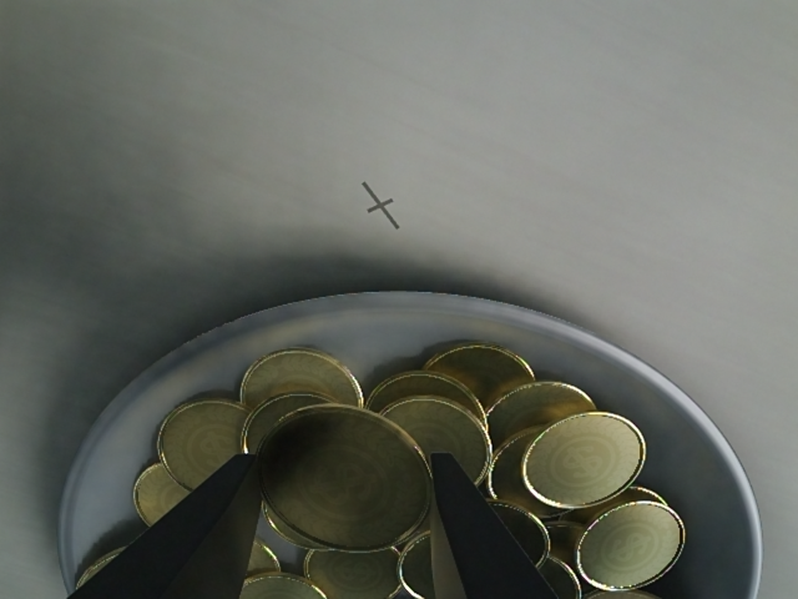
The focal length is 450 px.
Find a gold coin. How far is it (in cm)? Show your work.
Position in the image: (306, 481)
Opposite edges: (259, 477), (431, 477)
Apparent size = 431 - 259 = 172 px
Real size ~ 3.2 cm
Distance = focal length * real size / apparent size = 450 * 3.2 / 172 = 8.4 cm
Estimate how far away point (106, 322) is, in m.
0.12
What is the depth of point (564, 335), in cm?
9.8
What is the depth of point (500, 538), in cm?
6.3
